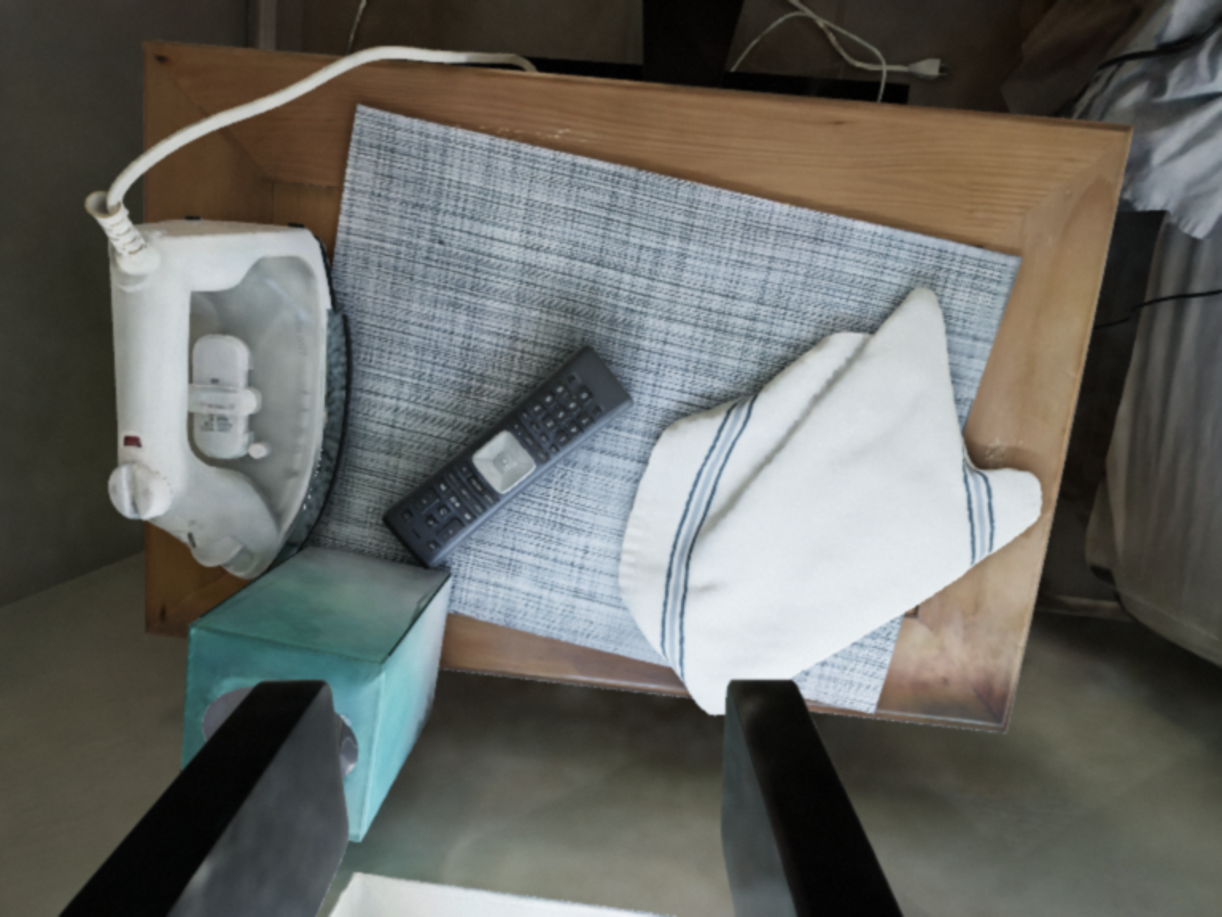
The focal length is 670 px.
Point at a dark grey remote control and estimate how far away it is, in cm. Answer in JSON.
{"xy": [459, 481], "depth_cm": 44.8}
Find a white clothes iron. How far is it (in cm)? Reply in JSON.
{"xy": [193, 387], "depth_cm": 40.7}
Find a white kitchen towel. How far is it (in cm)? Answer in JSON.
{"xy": [874, 473], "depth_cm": 45.1}
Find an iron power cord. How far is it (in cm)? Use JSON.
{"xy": [186, 134], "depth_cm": 30.2}
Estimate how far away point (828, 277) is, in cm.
44.1
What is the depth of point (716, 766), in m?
0.547
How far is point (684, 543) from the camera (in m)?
0.471
